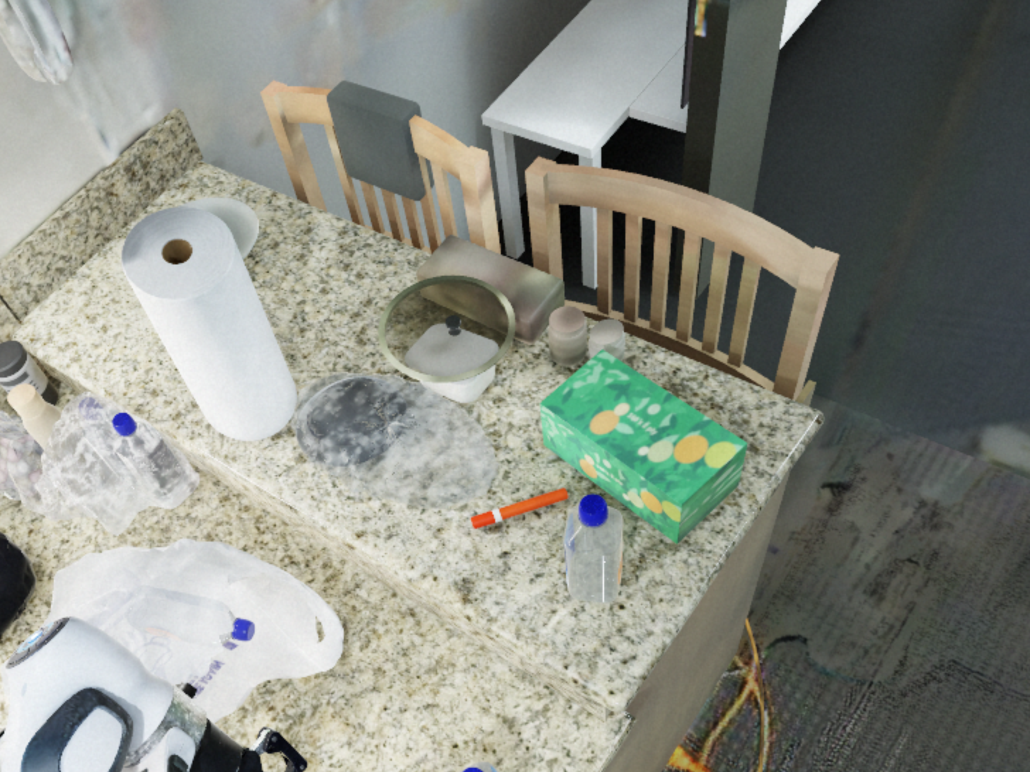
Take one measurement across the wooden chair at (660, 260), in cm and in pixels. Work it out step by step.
Physical size ≈ 47.4 cm
Opposite edges: (527, 207), (820, 325)
Apparent size = √((820 - 527)² + (325 - 207)²) = 316 px
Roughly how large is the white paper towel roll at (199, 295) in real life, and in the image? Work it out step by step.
Physical size ≈ 33.7 cm
Opposite edges: (157, 211), (269, 436)
Apparent size = √((269 - 157)² + (436 - 211)²) = 251 px
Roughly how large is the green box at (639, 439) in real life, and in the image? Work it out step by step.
Physical size ≈ 24.2 cm
Opposite edges: (563, 382), (721, 500)
Apparent size = √((721 - 563)² + (500 - 382)²) = 197 px
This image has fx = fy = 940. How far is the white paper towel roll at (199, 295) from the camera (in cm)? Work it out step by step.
Distance from the camera = focal length · physical size / apparent size = 940 · 33.7 / 251 = 126.2 cm
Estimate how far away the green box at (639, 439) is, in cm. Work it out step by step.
Distance from the camera = focal length · physical size / apparent size = 940 · 24.2 / 197 = 115.5 cm
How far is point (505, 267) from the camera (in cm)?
136.8
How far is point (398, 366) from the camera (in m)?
1.289
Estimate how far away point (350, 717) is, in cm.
123.8
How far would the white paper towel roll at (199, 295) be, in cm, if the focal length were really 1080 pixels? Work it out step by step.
Distance from the camera = focal length · physical size / apparent size = 1080 · 33.7 / 251 = 145.0 cm
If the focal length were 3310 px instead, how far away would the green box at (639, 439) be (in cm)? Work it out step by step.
Distance from the camera = focal length · physical size / apparent size = 3310 · 24.2 / 197 = 406.6 cm
